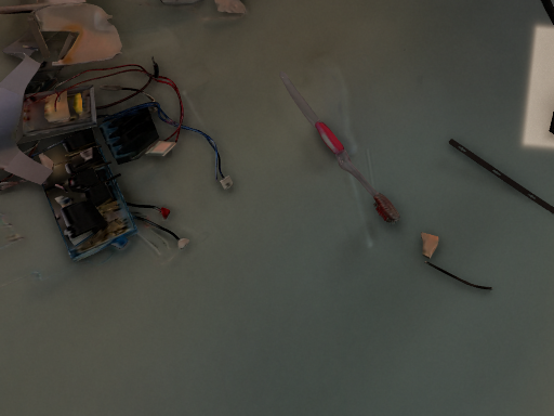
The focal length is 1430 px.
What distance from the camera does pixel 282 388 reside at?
1293 millimetres

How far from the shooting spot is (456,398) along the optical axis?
127.2 cm

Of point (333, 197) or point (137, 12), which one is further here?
point (137, 12)

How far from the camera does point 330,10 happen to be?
142.8 cm

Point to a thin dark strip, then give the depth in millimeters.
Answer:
[504, 178], 1337 millimeters

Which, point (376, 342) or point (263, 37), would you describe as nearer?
point (376, 342)

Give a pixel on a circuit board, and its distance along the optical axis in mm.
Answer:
(84, 171), 1366 mm

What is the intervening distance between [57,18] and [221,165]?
21.3cm

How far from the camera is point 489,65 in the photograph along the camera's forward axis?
138.5 cm

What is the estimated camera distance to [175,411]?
4.255 ft

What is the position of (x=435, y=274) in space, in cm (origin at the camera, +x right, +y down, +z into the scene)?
(14.6, 6.1, 131.5)

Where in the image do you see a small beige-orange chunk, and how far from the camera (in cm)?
(430, 248), 131.7 cm

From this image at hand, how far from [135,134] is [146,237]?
10.7 centimetres

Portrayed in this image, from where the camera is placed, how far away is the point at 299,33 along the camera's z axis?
4.667 ft

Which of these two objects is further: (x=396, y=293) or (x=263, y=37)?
(x=263, y=37)

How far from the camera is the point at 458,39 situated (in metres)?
1.400

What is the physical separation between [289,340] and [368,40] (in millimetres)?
315

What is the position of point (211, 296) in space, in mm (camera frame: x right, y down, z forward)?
(-61, 82, 1333)

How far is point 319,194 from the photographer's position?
4.453 ft

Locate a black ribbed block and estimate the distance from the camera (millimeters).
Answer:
(132,134), 1393 millimeters

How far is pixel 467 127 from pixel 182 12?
1.033 ft
